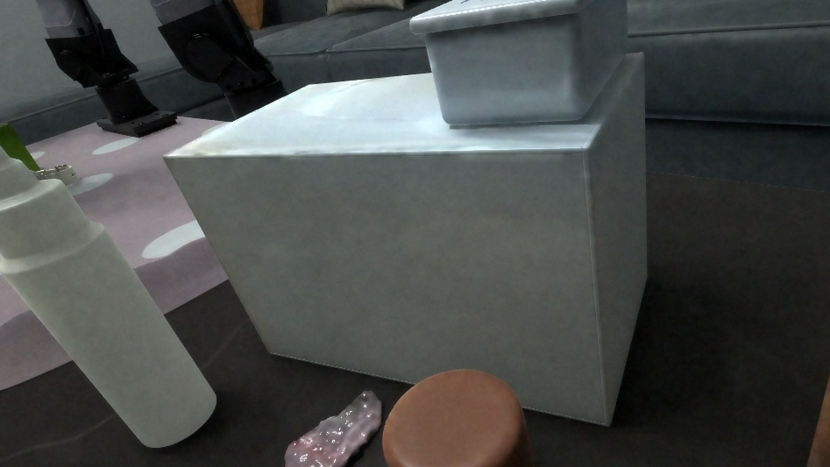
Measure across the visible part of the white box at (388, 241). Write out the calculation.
Physical span ~ 19.7 cm
Endpoints: (210, 244), (646, 238)
Span in pixels = sqrt((646 - 210)**2 + (244 - 238)**2) = 436 px
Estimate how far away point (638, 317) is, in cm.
24.8
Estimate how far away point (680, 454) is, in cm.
18.4
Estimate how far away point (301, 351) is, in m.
0.261
